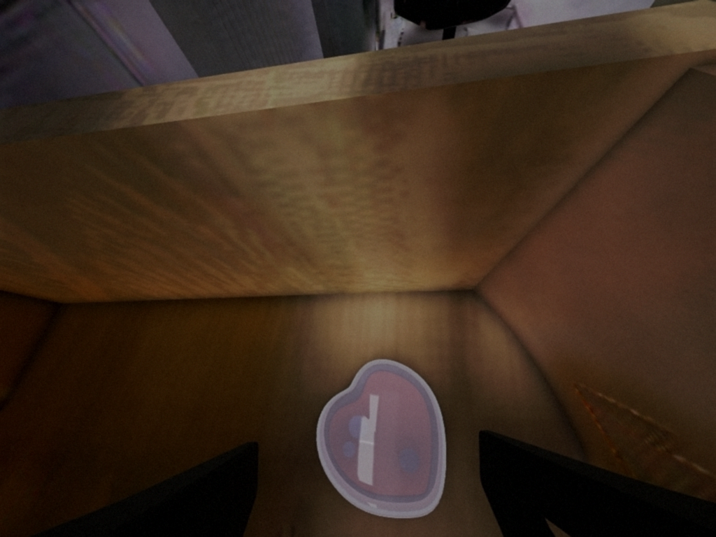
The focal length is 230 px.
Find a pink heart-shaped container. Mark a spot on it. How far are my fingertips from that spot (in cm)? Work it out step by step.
Where the fingertips would meet: at (368, 459), depth ~ 6.3 cm
Pink heart-shaped container: at (389, 454), depth ~ 8.9 cm
Ahead = object depth - fingertip depth = 8.9 - 6.3 = 2.6 cm
Right of the fingertips ~ 0.9 cm
Down from the fingertips ~ 2.0 cm
Distance = sqrt(ahead**2 + right**2 + down**2) = sqrt(2.6**2 + 0.9**2 + 2.0**2) = 3.4 cm
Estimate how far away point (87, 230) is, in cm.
7.6
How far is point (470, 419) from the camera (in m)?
0.102
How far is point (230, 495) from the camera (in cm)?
4.9
